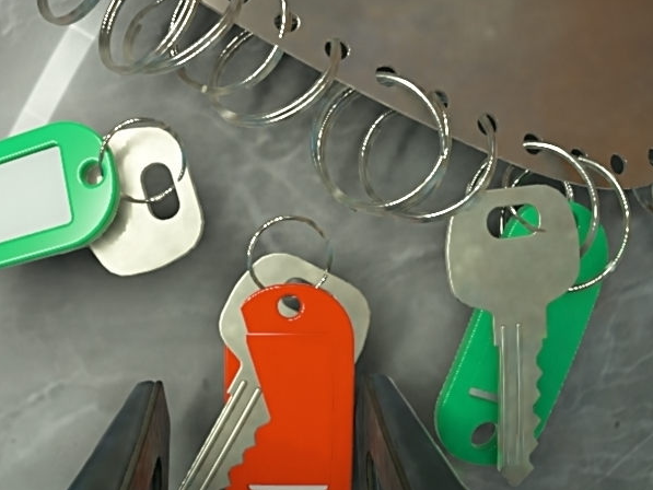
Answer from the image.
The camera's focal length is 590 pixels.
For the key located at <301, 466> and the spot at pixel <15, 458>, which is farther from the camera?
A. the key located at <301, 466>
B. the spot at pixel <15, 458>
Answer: B
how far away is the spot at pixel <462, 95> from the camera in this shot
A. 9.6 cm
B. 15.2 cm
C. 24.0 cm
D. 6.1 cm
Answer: A
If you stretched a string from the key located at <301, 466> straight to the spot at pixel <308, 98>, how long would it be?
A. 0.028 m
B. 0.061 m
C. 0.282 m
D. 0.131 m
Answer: B
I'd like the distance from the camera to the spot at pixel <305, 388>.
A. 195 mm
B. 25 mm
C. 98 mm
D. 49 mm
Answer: C
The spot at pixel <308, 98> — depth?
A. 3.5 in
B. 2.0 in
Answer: A
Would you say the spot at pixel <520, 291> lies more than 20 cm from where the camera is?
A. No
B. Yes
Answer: A
